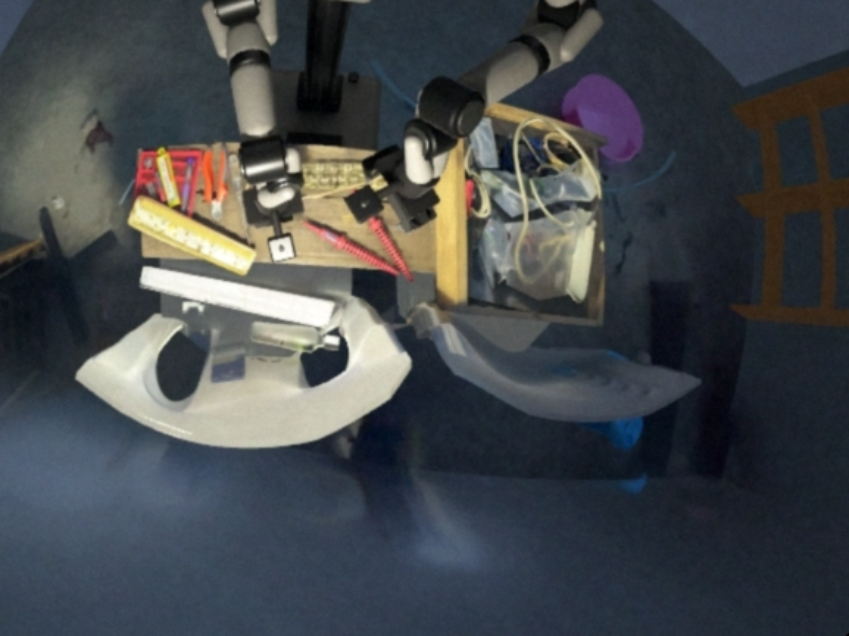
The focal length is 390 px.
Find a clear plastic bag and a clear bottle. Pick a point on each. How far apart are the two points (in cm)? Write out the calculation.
Clear plastic bag: pixel (489, 249), depth ≈ 74.2 cm
Clear bottle: pixel (261, 334), depth ≈ 78.3 cm
Offset in the image plane ≈ 49.5 cm
Depth offset = 78.3 − 74.2 = 4.1 cm
Straight-line distance = √(offset in the image plane² + depth offset²) = √(49.5² + 4.1²) = 49.7 cm
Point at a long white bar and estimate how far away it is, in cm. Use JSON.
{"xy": [228, 292], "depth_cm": 77.5}
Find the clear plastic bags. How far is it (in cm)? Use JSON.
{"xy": [546, 252], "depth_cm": 75.6}
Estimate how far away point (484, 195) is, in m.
0.72
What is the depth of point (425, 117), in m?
0.42
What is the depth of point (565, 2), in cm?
38.6
